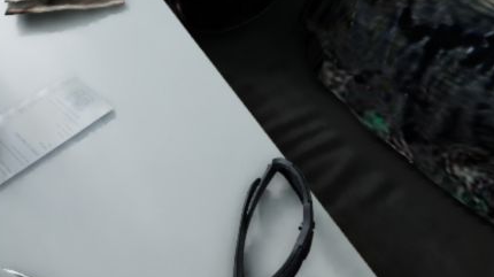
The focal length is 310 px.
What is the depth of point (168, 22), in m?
0.456
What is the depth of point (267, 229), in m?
0.287
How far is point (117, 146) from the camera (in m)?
0.336
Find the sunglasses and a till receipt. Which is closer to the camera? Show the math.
Sunglasses: pixel (305, 235), depth ≈ 24.0 cm
Till receipt: pixel (41, 113), depth ≈ 35.7 cm
Comparison: 24.0 < 35.7
Answer: sunglasses
